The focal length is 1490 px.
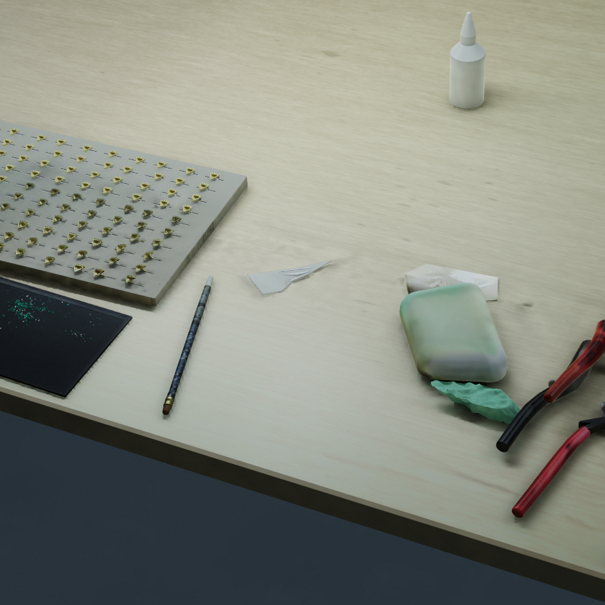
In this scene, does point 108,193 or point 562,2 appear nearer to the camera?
point 108,193

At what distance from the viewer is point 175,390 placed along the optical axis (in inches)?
48.82

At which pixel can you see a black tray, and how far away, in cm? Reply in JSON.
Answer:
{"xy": [45, 346], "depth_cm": 129.3}

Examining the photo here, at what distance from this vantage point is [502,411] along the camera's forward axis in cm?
119.4

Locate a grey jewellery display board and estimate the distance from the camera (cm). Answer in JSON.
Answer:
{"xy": [213, 200], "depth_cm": 142.4}

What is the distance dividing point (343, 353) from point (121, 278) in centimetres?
22.1

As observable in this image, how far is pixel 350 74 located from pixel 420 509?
619 mm

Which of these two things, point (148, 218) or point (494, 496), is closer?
point (494, 496)

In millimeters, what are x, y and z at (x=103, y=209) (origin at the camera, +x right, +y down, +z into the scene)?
(-189, -89, 1422)

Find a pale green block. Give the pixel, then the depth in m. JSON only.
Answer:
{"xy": [464, 349], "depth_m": 1.225}

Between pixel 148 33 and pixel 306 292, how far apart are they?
49.6cm

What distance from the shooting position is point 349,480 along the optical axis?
1.161 m

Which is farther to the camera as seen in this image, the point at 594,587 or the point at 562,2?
the point at 562,2

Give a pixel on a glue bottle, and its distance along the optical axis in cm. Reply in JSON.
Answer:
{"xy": [465, 67], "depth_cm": 150.6}

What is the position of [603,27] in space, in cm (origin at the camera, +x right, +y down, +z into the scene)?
(33.3, -30.4, 165.1)

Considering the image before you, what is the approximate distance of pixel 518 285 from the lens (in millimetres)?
1327

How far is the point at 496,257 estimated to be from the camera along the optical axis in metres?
1.358

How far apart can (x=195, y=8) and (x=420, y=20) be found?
0.261 m

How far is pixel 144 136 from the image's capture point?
5.031 feet

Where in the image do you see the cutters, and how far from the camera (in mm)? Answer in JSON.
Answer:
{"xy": [602, 334], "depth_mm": 1235}

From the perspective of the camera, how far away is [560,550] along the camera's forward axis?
3.602 feet

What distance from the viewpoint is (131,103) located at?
5.188ft
